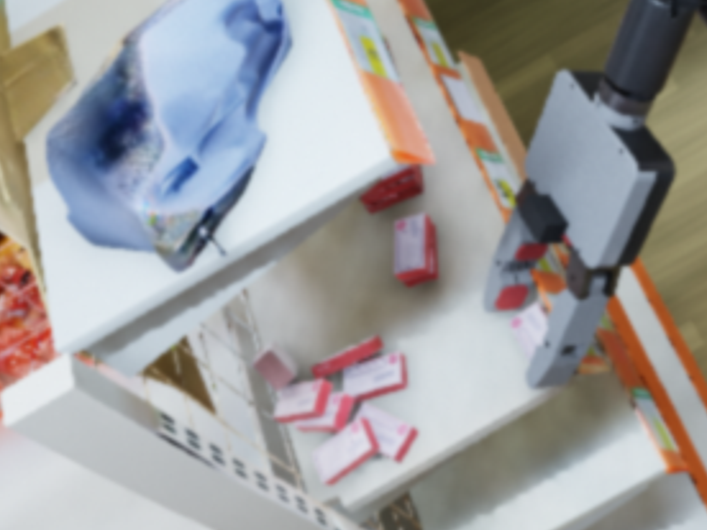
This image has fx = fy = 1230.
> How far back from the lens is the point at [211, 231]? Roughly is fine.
Maybe 91 cm.
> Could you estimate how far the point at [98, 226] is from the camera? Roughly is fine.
Somewhere near 93 cm.
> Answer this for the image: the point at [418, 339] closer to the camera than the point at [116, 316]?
nope
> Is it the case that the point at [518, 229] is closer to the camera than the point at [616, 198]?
nope
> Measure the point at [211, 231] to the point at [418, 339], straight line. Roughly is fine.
That's roughly 39 cm.
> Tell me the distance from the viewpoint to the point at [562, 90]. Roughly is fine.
Maybe 103 cm.
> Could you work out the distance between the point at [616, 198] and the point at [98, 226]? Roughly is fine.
39 cm or so.
